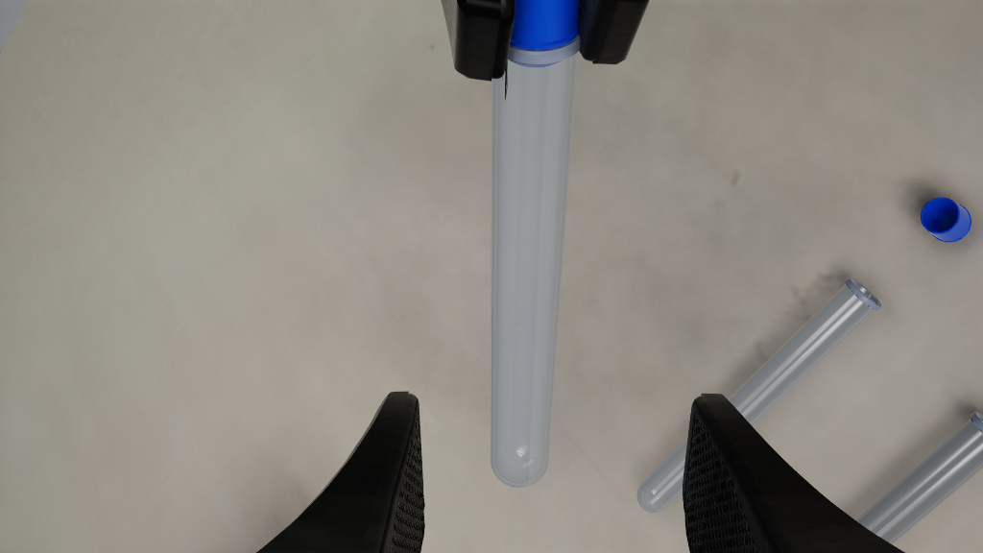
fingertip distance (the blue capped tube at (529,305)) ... 2.4 centimetres
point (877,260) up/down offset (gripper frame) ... down: 5.0 centimetres
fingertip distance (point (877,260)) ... 21.1 centimetres
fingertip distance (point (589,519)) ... 23.4 centimetres
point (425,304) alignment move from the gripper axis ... left: 4.0 centimetres; down: 12.3 centimetres
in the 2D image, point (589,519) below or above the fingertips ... below
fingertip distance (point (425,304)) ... 29.5 centimetres
